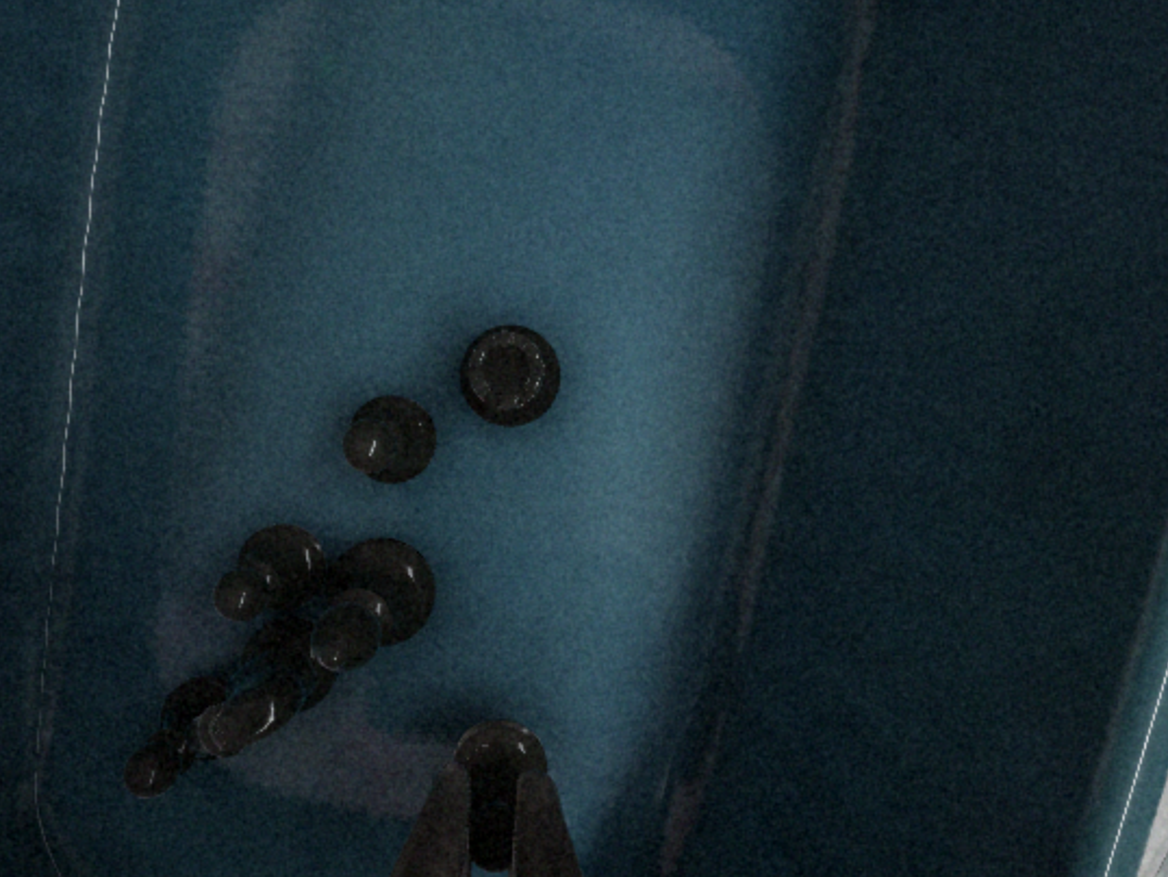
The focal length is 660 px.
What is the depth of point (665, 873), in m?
0.13
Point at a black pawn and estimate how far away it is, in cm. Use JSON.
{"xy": [268, 576], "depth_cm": 10.9}
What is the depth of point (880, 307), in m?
0.10
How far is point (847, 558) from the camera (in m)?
0.10
